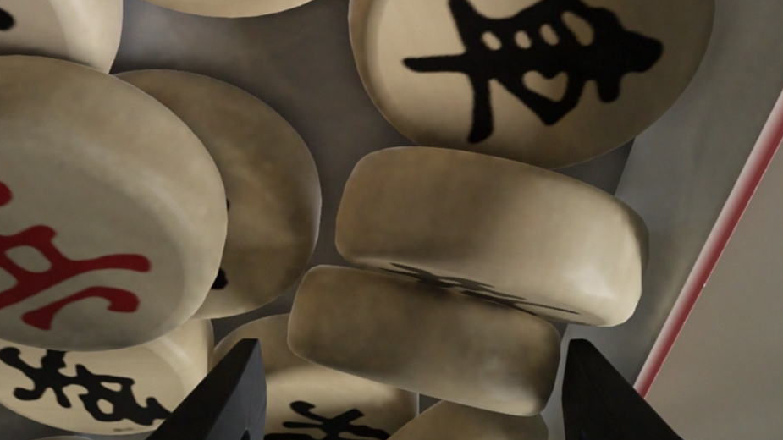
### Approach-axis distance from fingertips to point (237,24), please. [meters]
0.014 metres

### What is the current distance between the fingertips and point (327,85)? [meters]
0.049 metres

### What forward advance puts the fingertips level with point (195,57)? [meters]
0.015 metres

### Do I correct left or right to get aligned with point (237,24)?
left

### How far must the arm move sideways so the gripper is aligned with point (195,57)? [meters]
left 0.033 metres

